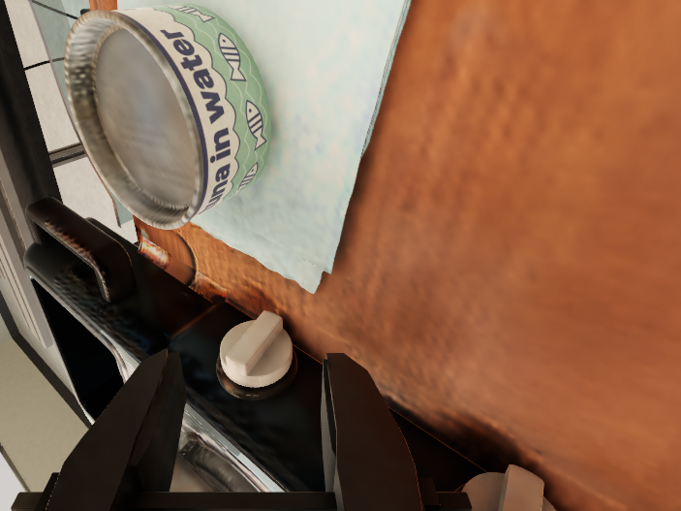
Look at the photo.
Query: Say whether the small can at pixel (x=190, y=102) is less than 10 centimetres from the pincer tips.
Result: Yes.
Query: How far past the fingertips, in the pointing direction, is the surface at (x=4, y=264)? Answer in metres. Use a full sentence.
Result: The remaining forward travel before the fingers are even with the surface at (x=4, y=264) is 0.189 metres.
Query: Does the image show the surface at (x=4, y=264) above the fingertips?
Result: Yes.
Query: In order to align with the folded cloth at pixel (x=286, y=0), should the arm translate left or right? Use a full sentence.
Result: The side of the gripper that the folded cloth at pixel (x=286, y=0) is on is the right.
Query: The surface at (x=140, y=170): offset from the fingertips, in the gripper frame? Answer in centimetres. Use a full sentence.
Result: The TCP reaches the surface at (x=140, y=170) after a tool-frame translation of 3.9 centimetres left, 5.1 centimetres up and 4.2 centimetres forward.
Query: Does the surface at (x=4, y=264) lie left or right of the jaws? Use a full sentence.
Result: The surface at (x=4, y=264) lies to the gripper's left.
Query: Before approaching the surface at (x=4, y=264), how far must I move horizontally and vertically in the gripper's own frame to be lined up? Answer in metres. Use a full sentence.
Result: The alignment correction needed for the surface at (x=4, y=264) in the end effector's frame is 0.215 metres left and 0.089 metres down.
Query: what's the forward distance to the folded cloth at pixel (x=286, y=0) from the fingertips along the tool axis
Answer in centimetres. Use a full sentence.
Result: The remaining forward travel before the fingers are even with the folded cloth at pixel (x=286, y=0) is 2.6 centimetres.
